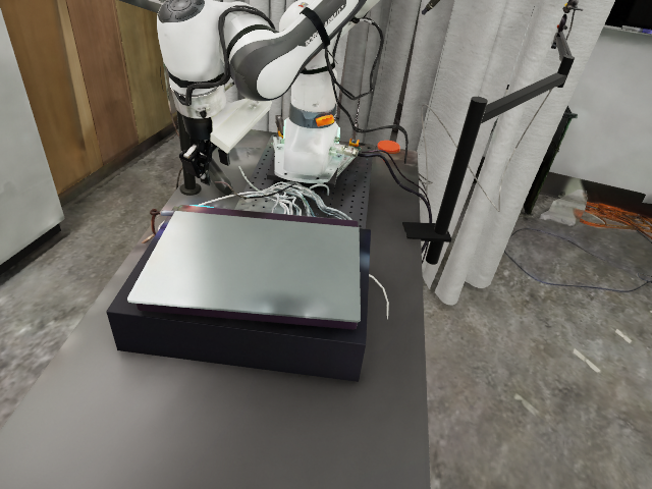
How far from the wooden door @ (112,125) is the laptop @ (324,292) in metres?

2.29 meters

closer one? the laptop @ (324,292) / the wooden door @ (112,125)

The laptop

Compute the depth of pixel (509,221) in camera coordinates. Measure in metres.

2.01 meters

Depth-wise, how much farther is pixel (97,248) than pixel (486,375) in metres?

0.38 meters

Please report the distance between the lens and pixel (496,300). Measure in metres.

2.22 meters

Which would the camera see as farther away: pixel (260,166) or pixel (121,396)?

Pixel (260,166)

